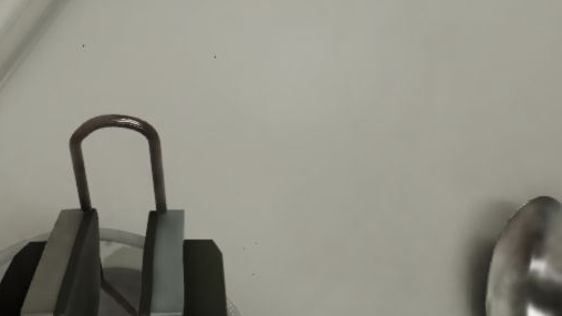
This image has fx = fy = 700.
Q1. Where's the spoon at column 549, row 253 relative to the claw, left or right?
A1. Pretty sure it's right.

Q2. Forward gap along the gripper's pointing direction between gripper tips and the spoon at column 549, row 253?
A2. 0.09 m ahead.

